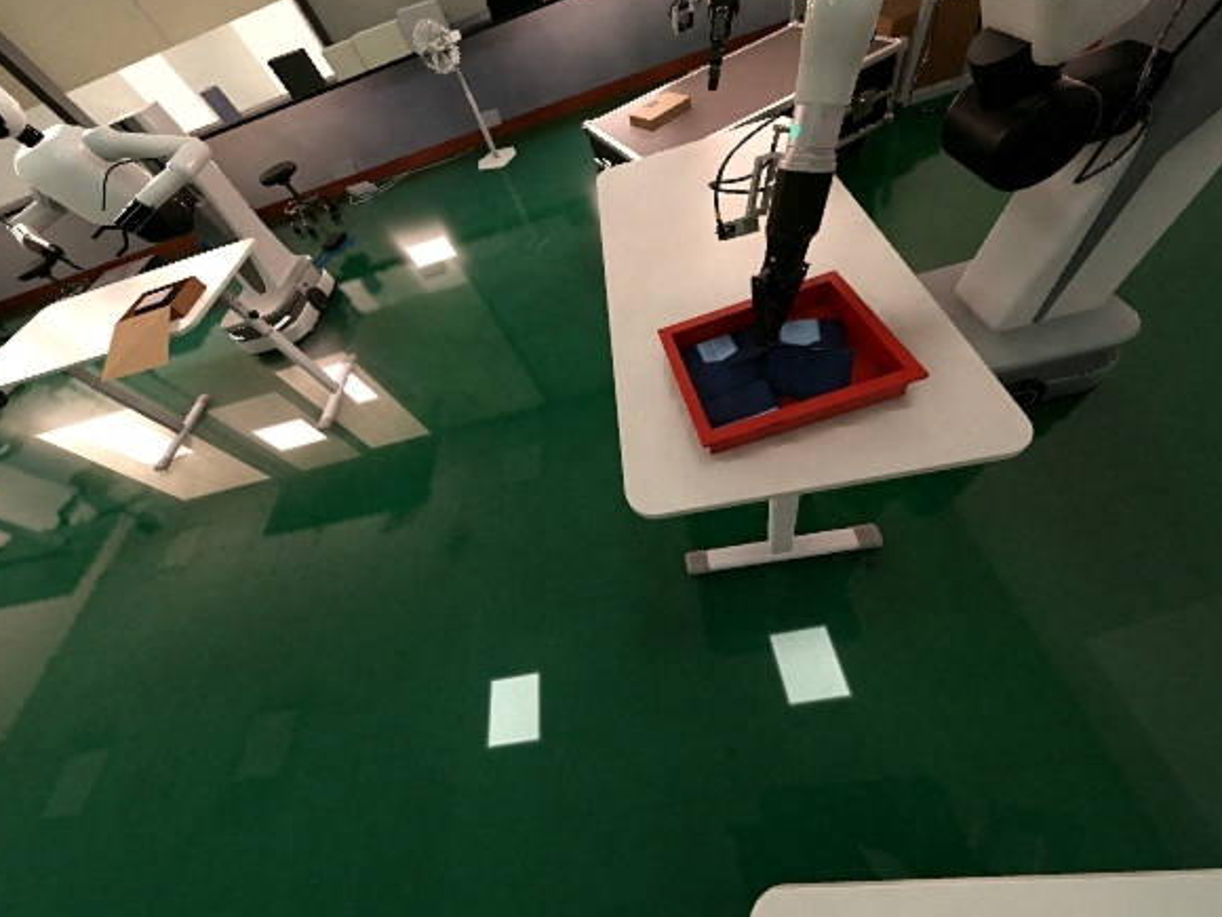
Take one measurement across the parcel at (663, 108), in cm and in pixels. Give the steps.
Physical span: about 27.8 cm
Opposite edges: (635, 126), (686, 95)
Span in the image = sqrt((686 - 635)^2 + (126 - 95)^2) = 60 px
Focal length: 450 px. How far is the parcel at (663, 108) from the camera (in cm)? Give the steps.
Distance from the camera = focal length * physical span / span in the image = 450 * 27.8 / 60 = 208.5 cm
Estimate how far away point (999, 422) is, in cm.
65.1
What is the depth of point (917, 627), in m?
1.14
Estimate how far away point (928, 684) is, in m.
1.07
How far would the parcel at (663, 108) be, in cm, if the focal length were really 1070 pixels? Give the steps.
Distance from the camera = focal length * physical span / span in the image = 1070 * 27.8 / 60 = 495.8 cm
